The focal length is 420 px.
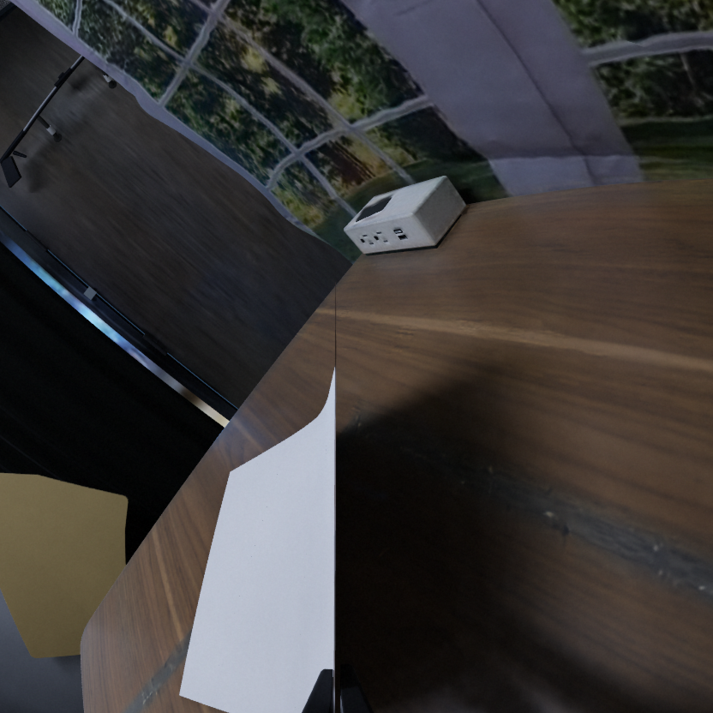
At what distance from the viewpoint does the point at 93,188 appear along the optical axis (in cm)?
127.6

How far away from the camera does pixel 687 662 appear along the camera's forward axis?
0.301ft

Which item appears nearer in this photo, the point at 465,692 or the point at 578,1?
the point at 465,692

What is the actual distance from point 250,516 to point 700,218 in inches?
15.67

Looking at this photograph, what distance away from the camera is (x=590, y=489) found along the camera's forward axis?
0.171 meters

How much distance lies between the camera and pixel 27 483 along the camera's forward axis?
1.099 metres

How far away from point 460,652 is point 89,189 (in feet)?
5.564

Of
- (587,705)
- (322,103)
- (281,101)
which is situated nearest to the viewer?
(587,705)

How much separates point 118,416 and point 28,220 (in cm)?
84.6

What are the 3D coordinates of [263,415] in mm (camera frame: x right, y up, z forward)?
(-99, -62, 441)

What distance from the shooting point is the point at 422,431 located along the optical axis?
27.3 centimetres

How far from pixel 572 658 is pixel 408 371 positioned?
233mm

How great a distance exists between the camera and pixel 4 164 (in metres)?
1.004

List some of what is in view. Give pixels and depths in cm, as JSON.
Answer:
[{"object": "white small box", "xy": [400, 213], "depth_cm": 41.7}, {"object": "white paper", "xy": [281, 661], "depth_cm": 18.6}]

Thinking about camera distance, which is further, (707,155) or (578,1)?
(707,155)

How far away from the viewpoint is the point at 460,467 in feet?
0.763

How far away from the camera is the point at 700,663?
8.8cm

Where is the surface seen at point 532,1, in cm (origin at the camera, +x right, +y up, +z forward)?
(11.3, 22.7, 18.7)
